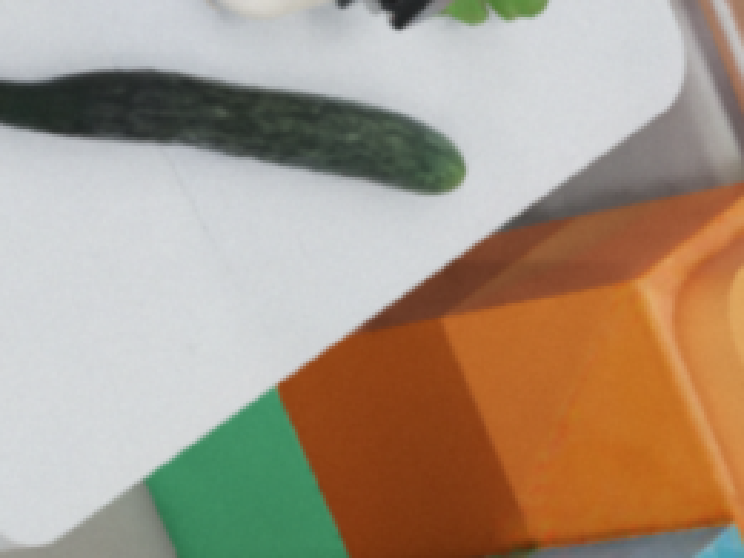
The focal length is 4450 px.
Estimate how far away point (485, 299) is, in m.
2.645
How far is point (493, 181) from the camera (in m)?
2.307
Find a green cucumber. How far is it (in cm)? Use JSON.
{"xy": [379, 158], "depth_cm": 218.9}
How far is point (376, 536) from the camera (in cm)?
275.2
